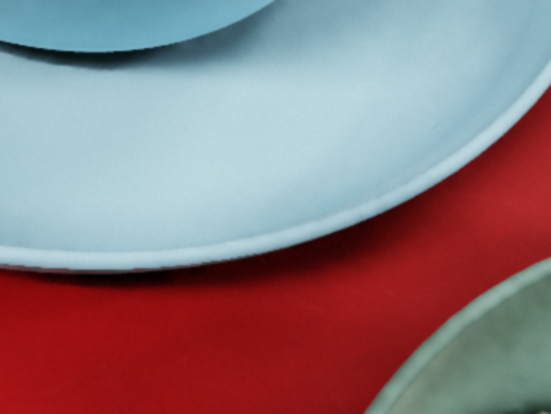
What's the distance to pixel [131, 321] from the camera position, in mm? Close to 145 mm.
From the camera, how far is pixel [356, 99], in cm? Its depth is about 17 cm.
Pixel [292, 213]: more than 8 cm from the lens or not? Yes
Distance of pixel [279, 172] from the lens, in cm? That's 16 cm.
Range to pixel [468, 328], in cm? 10 cm, roughly.
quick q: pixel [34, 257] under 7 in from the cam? Yes
